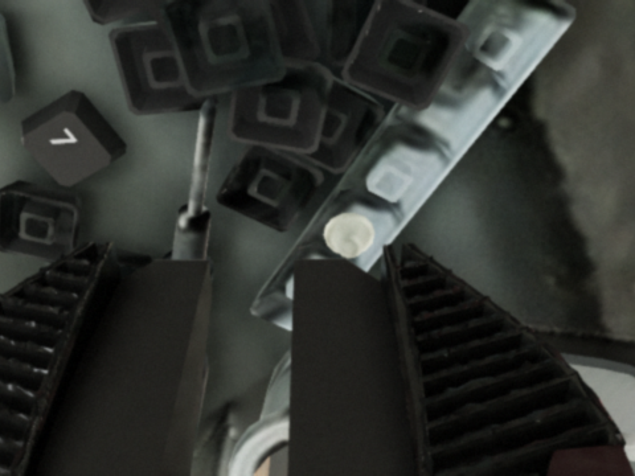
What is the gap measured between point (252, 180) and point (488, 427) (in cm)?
8.1

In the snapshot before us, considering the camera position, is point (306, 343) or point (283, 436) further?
point (283, 436)

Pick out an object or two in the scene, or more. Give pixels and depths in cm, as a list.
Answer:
- black keycap (49, 135): 14.1 cm
- rubber dome (348, 238): 14.9 cm

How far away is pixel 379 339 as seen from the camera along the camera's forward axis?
102 millimetres

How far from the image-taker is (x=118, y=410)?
0.089 metres

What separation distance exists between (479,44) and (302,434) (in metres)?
0.080

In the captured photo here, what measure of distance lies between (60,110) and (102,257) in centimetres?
4.6

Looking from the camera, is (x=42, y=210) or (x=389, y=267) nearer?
(x=389, y=267)

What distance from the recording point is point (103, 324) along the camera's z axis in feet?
0.343

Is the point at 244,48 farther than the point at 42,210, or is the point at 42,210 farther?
the point at 42,210

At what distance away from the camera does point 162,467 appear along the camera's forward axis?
8.2 cm

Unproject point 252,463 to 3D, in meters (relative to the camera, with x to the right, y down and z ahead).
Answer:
(-0.014, 0.049, 0.155)

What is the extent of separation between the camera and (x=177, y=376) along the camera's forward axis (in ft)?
0.312

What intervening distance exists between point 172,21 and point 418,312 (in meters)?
0.061

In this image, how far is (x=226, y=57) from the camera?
0.390 ft

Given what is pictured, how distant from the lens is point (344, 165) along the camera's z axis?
14.5cm

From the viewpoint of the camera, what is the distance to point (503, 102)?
137mm

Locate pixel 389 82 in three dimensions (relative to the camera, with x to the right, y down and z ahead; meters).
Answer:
(0.013, -0.028, 0.131)
